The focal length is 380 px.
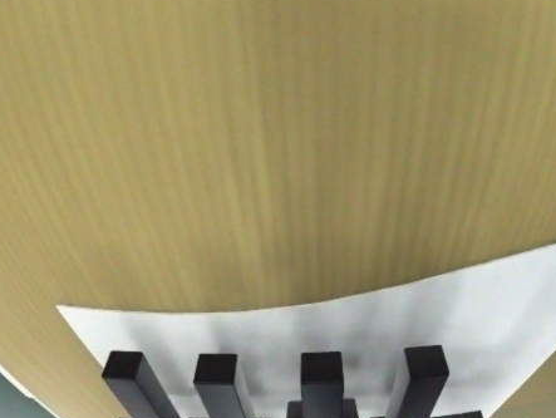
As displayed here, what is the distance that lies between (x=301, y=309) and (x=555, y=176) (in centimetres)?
10.7

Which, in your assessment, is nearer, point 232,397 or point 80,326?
point 232,397

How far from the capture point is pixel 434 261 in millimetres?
129

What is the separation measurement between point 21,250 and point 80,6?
0.335 ft

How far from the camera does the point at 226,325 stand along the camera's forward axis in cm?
15.4

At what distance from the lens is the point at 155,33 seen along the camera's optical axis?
3.38 inches

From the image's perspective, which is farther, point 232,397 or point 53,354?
point 53,354

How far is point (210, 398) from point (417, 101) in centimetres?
12.7

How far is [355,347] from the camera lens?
161 mm

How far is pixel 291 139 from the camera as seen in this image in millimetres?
104

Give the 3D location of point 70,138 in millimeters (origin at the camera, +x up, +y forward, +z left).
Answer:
(23, 104, 63)

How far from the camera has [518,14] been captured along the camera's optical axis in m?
0.076

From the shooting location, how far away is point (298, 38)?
86 millimetres

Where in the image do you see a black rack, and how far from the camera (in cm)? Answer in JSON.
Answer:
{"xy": [229, 406], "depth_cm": 13.7}

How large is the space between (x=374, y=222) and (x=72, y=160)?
0.324 feet

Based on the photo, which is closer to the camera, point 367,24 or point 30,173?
point 367,24

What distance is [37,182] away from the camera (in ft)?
0.372

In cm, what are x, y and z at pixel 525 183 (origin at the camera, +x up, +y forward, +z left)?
(1.1, 10.6, -8.0)
